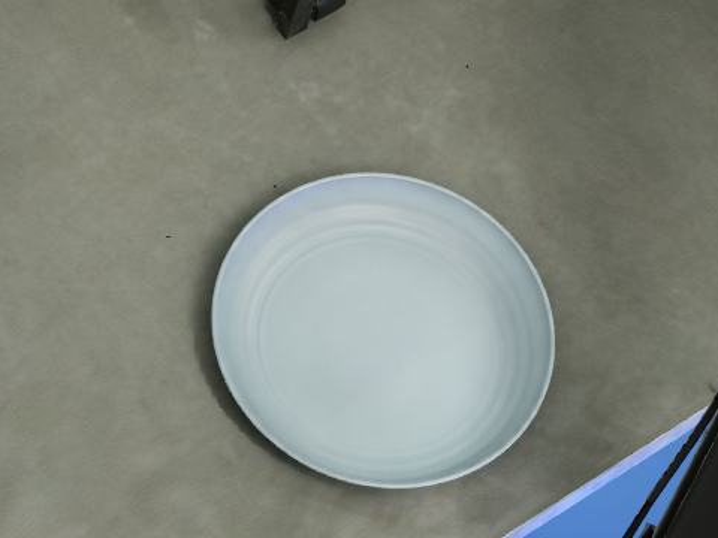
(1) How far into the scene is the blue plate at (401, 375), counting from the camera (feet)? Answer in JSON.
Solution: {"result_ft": 6}
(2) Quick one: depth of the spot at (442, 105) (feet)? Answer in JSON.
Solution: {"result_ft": 7}
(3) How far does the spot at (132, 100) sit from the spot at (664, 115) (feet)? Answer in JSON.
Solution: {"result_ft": 1}
